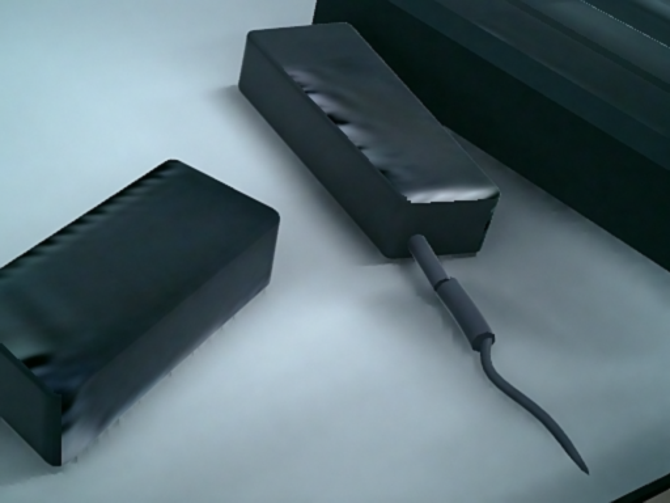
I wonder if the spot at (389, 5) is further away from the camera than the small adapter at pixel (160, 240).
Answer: yes
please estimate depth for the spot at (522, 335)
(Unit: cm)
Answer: That's 42.4 centimetres.
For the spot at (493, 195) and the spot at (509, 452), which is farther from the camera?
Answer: Farther: the spot at (493, 195)
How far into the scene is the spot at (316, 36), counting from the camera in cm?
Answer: Maybe 50.8 centimetres.
